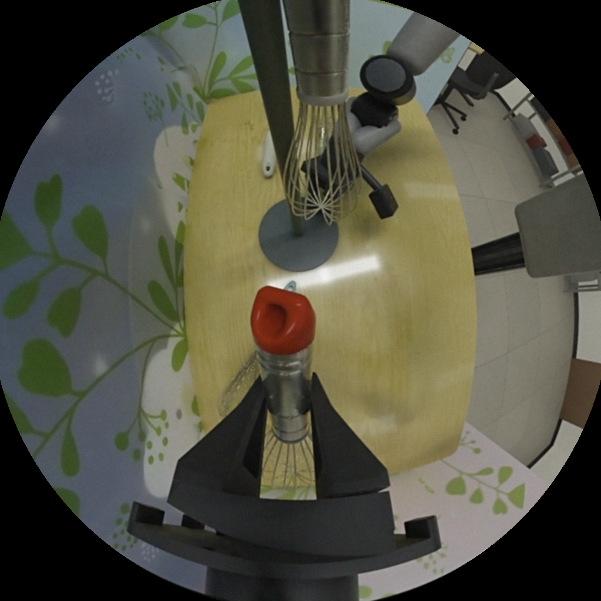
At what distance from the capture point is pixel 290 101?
9.3cm

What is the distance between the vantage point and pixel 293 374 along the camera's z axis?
0.087m

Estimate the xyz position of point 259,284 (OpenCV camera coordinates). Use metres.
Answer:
(-0.072, -0.027, 0.365)

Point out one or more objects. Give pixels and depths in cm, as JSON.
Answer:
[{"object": "silver whisk", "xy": [276, 332], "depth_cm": 8.0}]

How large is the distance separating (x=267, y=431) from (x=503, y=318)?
67.29 inches

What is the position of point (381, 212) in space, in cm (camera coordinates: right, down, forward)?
(11.3, -12.3, 26.7)

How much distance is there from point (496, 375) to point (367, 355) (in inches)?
62.85

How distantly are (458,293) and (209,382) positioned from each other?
1.726ft

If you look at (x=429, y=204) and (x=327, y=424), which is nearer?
(x=327, y=424)

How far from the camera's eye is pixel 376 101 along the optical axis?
6.96 inches

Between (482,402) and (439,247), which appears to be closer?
(439,247)

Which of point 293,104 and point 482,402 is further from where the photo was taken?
point 482,402

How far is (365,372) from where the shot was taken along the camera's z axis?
0.359 metres

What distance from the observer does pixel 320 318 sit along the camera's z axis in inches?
14.25

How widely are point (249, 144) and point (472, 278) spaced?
55.9 cm

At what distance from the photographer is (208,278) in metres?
0.368

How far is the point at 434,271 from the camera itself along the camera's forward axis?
357mm

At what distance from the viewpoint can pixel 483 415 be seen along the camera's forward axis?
1056 millimetres
